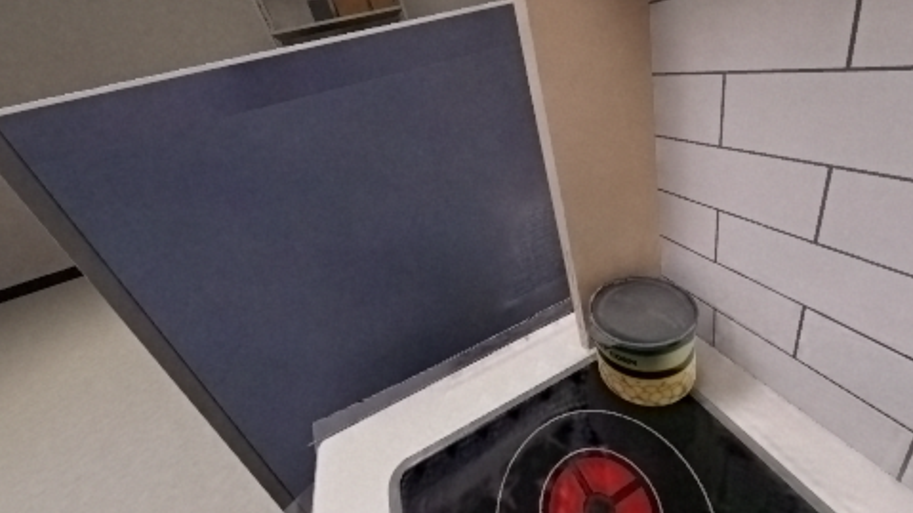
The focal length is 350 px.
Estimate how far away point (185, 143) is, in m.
0.301
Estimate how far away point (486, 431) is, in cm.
22.9
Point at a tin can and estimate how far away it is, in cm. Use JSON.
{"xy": [633, 327], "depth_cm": 21.4}
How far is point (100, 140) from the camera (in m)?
0.280
